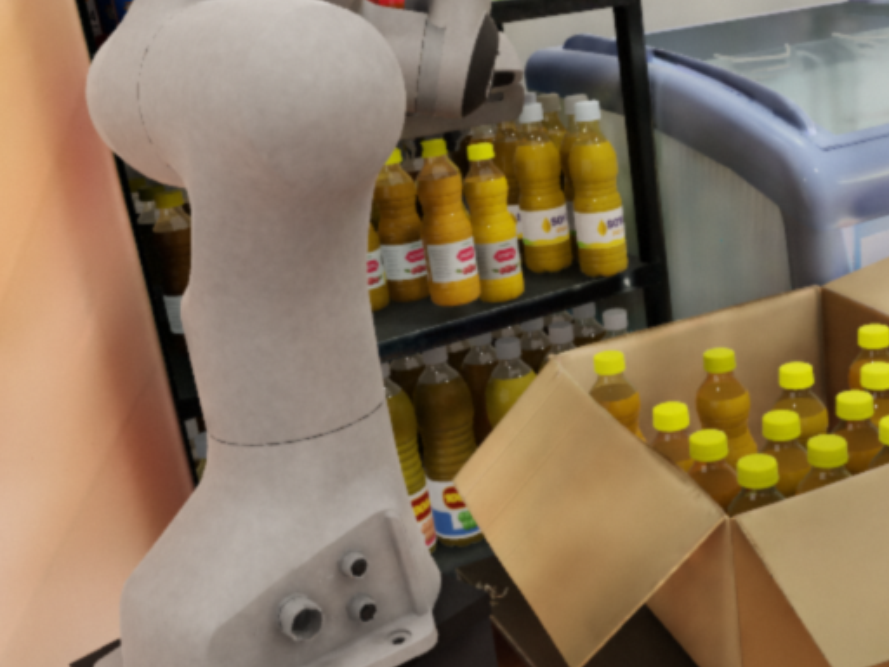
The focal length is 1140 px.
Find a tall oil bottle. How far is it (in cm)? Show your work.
Location: (592, 184)
Edge pixels: (588, 121), (605, 275)
Size in pixels = sqrt((605 - 588)**2 + (275 - 121)**2) = 155 px
Actual size ~ 19.9 cm
Depth = focal length * actual size / size in pixels = 1140 * 19.9 / 155 = 146.4 cm
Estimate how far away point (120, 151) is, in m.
0.674
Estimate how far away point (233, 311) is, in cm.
63.3
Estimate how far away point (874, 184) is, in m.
1.341
